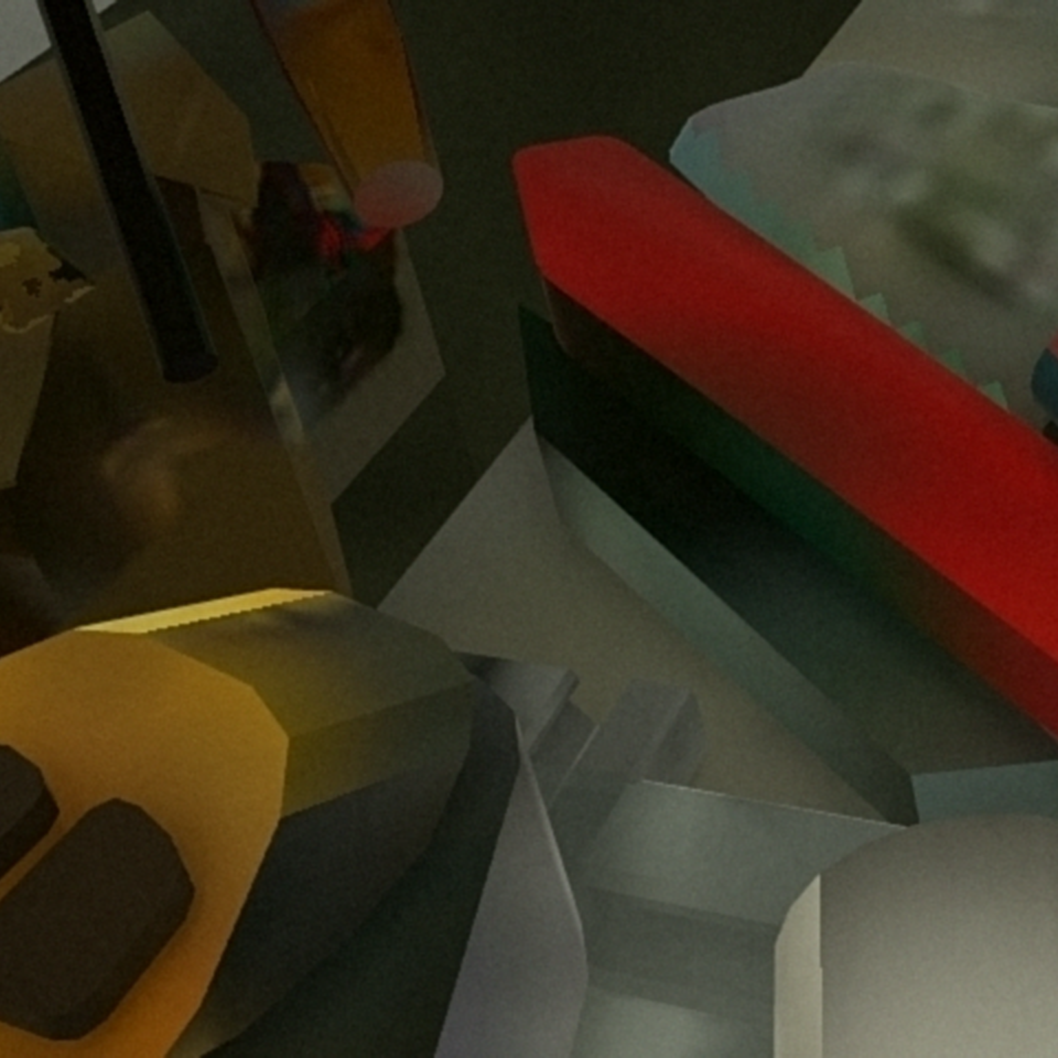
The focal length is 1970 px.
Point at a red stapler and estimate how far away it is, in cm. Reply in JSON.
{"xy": [682, 437], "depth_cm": 24.8}
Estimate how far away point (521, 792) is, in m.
0.177
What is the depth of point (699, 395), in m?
0.238
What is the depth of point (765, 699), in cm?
24.1
